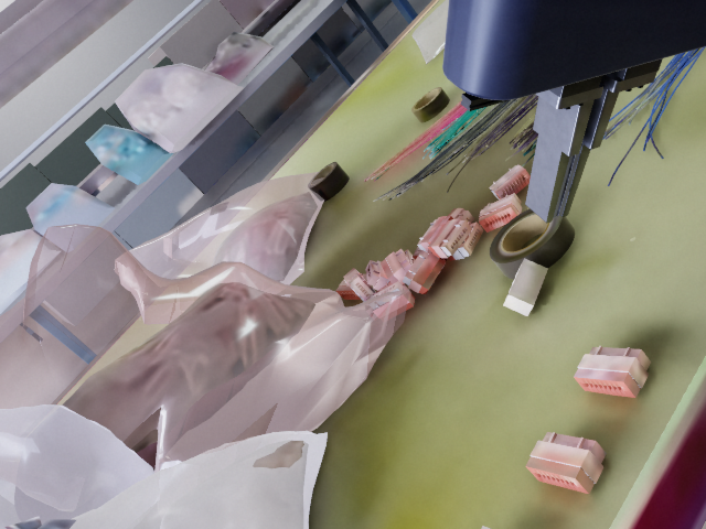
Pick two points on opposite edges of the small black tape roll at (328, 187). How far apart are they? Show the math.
Real size ≈ 4.6 cm
Opposite edges: (316, 193), (341, 168)
Apparent size = √((341 - 316)² + (193 - 168)²) = 35 px
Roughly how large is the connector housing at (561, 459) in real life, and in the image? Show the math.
Real size ≈ 3.4 cm
Opposite edges: (531, 451), (602, 470)
Apparent size = √((602 - 531)² + (470 - 451)²) = 73 px
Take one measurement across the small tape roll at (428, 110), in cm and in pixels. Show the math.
Real size ≈ 4.6 cm
Opposite edges: (416, 116), (445, 93)
Apparent size = √((445 - 416)² + (116 - 93)²) = 37 px
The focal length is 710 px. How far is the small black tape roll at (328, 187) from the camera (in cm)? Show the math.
Distance = focal length × real size / apparent size = 710 × 4.6 / 35 = 93.3 cm
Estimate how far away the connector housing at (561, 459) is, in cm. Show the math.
Distance = focal length × real size / apparent size = 710 × 3.4 / 73 = 33.1 cm
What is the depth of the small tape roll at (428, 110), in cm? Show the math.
Distance = focal length × real size / apparent size = 710 × 4.6 / 37 = 88.3 cm
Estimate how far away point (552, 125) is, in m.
0.366
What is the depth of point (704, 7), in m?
0.329
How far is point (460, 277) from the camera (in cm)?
55.0
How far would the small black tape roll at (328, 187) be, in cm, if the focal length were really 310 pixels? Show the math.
Distance = focal length × real size / apparent size = 310 × 4.6 / 35 = 40.7 cm
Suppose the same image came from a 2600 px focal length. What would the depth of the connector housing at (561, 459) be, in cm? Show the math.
Distance = focal length × real size / apparent size = 2600 × 3.4 / 73 = 121.1 cm
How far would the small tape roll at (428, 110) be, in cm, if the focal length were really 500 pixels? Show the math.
Distance = focal length × real size / apparent size = 500 × 4.6 / 37 = 62.2 cm
